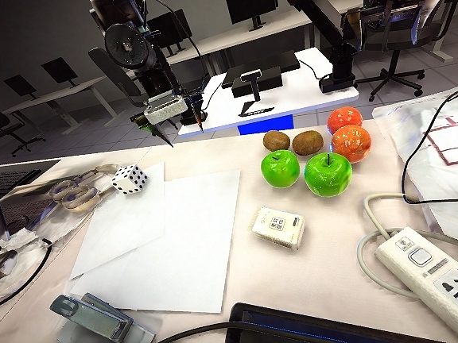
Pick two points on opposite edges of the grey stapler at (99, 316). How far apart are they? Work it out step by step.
Physical span ≈ 12.5 cm
Edges: (58, 296), (128, 331)
Span in pixels = sqrt((128 - 58)^2 + (331 - 296)^2) = 78 px
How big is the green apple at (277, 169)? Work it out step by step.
Physical span ≈ 7.6 cm
Edges: (262, 175), (298, 163)
Span in pixels = sqrt((298 - 262)^2 + (175 - 163)^2) = 38 px
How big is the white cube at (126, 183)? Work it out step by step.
Physical span ≈ 8.4 cm
Edges: (120, 192), (139, 168)
Span in pixels = sqrt((139 - 120)^2 + (192 - 168)^2) = 31 px
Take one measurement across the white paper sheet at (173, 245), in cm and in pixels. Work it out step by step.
Physical span ≈ 29.6 cm
Edges: (164, 310), (183, 178)
Span in pixels = sqrt((183 - 164)^2 + (310 - 178)^2) = 133 px
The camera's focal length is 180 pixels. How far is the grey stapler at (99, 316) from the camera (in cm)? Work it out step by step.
Distance from the camera = focal length * physical span / span in pixels = 180 * 12.5 / 78 = 28.8 cm
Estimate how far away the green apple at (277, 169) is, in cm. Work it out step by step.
Distance from the camera = focal length * physical span / span in pixels = 180 * 7.6 / 38 = 36.0 cm
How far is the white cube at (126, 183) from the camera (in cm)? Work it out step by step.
Distance from the camera = focal length * physical span / span in pixels = 180 * 8.4 / 31 = 48.8 cm
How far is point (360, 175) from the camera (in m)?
0.367
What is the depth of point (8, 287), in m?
0.404
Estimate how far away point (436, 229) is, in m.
0.245
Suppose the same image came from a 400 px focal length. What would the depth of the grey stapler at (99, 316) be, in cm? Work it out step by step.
Distance from the camera = focal length * physical span / span in pixels = 400 * 12.5 / 78 = 64.1 cm
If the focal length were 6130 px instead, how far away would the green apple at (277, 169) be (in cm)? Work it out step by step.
Distance from the camera = focal length * physical span / span in pixels = 6130 * 7.6 / 38 = 1226.0 cm
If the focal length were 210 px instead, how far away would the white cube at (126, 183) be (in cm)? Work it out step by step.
Distance from the camera = focal length * physical span / span in pixels = 210 * 8.4 / 31 = 56.9 cm
